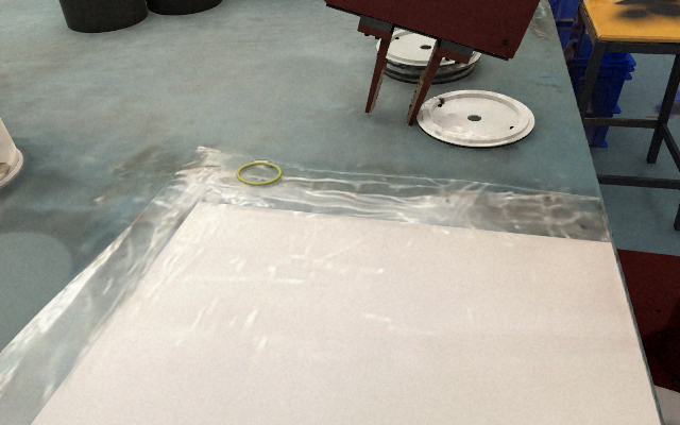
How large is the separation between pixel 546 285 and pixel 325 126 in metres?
0.231

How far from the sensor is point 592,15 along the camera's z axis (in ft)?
4.764

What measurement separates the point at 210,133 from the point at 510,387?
31.5 cm

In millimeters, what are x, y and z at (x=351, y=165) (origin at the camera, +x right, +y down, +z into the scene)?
(8, -35, 428)

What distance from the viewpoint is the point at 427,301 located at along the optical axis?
0.308m

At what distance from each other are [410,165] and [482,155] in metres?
0.056

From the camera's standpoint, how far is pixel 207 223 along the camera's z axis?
0.368 metres

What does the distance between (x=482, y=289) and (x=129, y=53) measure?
1.572 feet

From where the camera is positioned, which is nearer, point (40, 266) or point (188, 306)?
point (188, 306)

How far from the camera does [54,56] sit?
619 mm

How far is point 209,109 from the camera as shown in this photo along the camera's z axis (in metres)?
0.507

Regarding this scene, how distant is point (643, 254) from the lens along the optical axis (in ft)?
3.862

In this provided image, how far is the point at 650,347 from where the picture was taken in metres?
0.958

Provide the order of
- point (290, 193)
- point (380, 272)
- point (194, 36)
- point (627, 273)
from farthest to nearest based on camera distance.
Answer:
1. point (627, 273)
2. point (194, 36)
3. point (290, 193)
4. point (380, 272)

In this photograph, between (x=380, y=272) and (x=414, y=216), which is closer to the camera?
(x=380, y=272)

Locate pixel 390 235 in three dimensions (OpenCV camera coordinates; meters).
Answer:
(0.031, 0.014, 0.352)

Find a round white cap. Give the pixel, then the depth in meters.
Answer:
(505, 128), 0.456 meters

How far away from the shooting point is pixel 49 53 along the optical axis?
2.057 feet
